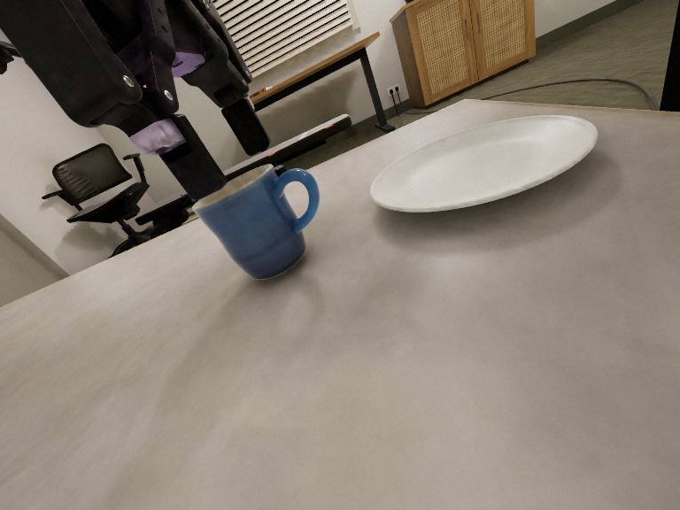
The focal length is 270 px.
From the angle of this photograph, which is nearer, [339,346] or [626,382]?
[626,382]

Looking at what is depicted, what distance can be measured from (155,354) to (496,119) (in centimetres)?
37.6

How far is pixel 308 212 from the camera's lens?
7.32 inches

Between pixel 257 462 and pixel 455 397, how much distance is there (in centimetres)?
7.3

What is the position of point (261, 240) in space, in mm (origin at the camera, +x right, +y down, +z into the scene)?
(-54, -10, 179)

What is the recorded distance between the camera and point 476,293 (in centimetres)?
12.1

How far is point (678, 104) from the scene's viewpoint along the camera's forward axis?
0.377 m

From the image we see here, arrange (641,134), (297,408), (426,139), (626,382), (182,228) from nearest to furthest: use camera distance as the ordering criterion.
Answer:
1. (626,382)
2. (297,408)
3. (641,134)
4. (426,139)
5. (182,228)

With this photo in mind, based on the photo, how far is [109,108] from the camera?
9.8 cm

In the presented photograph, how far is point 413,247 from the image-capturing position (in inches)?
6.55

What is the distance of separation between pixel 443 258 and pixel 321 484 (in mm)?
111

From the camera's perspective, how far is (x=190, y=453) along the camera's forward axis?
4.26 inches

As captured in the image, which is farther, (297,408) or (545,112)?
(545,112)

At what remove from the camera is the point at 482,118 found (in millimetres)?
316

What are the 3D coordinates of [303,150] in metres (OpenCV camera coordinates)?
(-0.192, -0.521, 1.347)

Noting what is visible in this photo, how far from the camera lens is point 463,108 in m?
0.385

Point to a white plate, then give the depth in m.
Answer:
[497, 157], 0.207 m

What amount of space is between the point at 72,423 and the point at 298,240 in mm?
175

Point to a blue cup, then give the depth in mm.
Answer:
(261, 219), 175 mm
